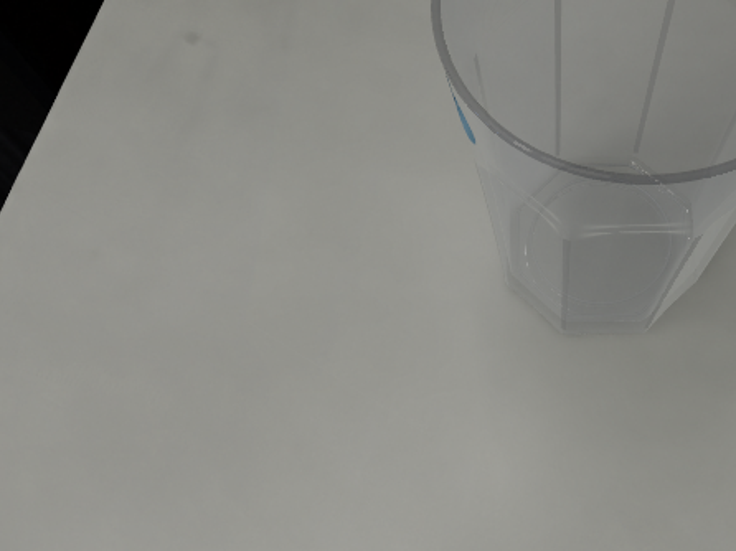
Could you estimate how far the point at column 408, row 363 is from the camera?
(1) 30.2 inches
(2) 13.9 inches
=> 2
How far is the clear drinking glass seen at column 639, row 60 away from the point at column 113, row 322?
(1) 8.2 inches
(2) 13.4 inches
=> 1
How far off is the clear drinking glass seen at column 639, row 60 from whoever took this picture?
(1) 8.2 inches
(2) 3.6 inches
(3) 5.5 inches
(4) 12.2 inches
=> 4
For this image, determine the depth of the point at column 411, row 357.
(1) 14.0 inches
(2) 25.2 inches
(3) 7.7 inches
=> 1
